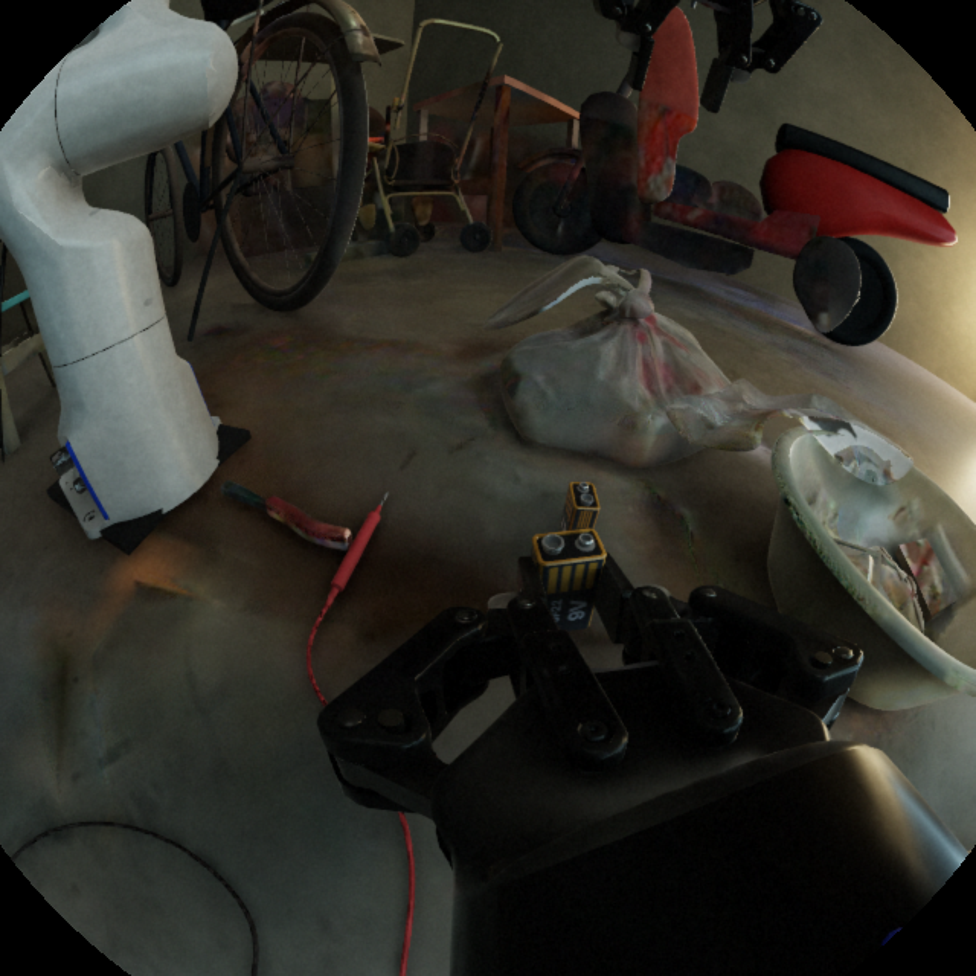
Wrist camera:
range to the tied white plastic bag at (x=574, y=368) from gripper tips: 8.3 inches
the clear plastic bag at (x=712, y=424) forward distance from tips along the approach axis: 5.0 inches
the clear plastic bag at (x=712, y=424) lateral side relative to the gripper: right
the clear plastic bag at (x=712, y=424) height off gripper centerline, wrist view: up by 2.2 inches
